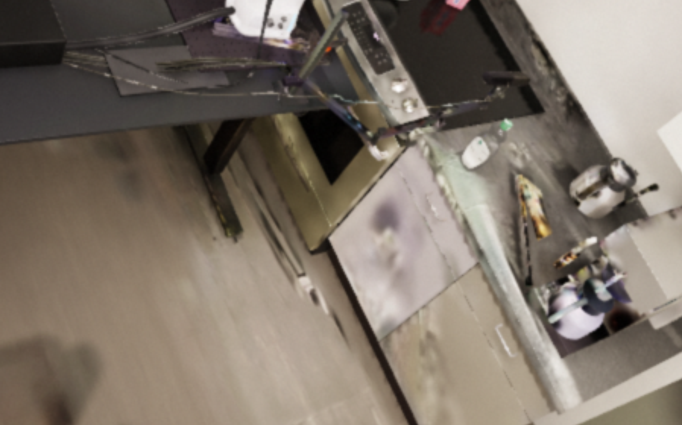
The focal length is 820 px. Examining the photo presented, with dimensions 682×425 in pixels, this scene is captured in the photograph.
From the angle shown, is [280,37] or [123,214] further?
[123,214]

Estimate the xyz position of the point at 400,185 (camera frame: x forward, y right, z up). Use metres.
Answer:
(2.766, 0.201, 0.090)

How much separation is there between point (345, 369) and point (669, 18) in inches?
66.27

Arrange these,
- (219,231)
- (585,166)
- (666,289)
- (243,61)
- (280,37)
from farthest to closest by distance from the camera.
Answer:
(219,231) > (585,166) > (280,37) > (243,61) > (666,289)

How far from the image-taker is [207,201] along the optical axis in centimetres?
324.1

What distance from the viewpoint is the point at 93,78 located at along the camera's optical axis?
7.070 ft

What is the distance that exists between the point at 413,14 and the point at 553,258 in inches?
38.74

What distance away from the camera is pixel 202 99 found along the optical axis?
2.277 meters

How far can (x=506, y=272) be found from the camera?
2.462m

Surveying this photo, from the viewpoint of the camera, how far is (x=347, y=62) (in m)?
2.817

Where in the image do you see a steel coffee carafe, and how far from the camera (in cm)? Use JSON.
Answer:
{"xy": [603, 181], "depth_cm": 262.3}

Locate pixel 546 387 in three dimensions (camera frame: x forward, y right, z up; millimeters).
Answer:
(2344, 598, -512)

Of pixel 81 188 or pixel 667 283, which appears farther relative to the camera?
pixel 81 188

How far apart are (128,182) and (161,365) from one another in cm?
73.0

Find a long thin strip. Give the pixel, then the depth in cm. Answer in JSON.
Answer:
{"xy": [527, 267], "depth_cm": 247.9}

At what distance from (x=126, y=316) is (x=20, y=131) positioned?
1.037 metres

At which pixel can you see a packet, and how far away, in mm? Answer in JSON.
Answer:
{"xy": [538, 225], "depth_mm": 2605}

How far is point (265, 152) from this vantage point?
3386mm

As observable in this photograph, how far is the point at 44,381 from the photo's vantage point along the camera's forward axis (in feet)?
8.658

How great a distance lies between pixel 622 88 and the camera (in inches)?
107.67
